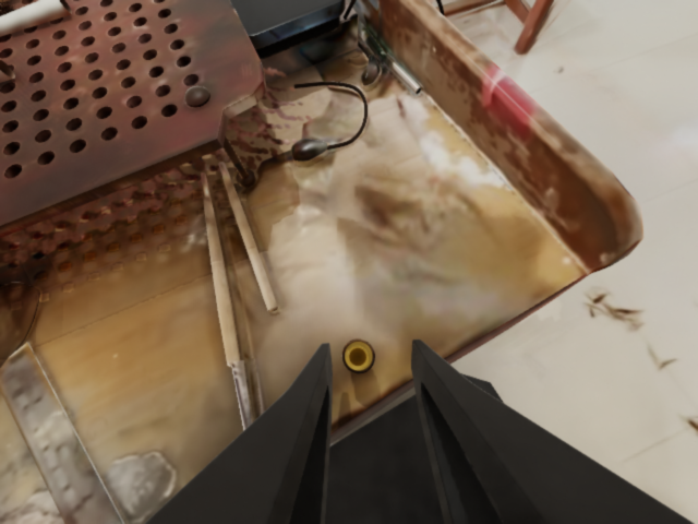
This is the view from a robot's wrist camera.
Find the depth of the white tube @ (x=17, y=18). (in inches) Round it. 6 inches.
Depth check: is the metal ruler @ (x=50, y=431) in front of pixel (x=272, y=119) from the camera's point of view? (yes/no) Yes.
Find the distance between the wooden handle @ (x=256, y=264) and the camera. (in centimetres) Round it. 16 centimetres.
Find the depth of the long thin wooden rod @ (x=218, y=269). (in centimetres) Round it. 16 centimetres.
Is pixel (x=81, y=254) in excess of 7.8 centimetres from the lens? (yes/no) Yes.
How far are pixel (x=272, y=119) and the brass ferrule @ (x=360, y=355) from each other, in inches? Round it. 7 inches.
